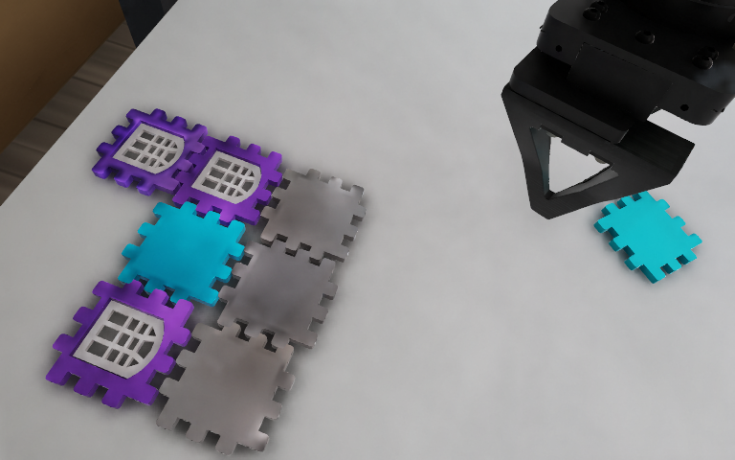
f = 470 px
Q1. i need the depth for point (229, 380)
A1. That's 209 millimeters.

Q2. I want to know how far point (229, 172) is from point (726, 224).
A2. Around 311 millimeters.

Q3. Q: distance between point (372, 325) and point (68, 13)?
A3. Estimated: 1325 millimeters.

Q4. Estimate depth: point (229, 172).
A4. That's 265 millimeters.

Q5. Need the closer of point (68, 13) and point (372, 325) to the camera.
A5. Point (372, 325), it seems.

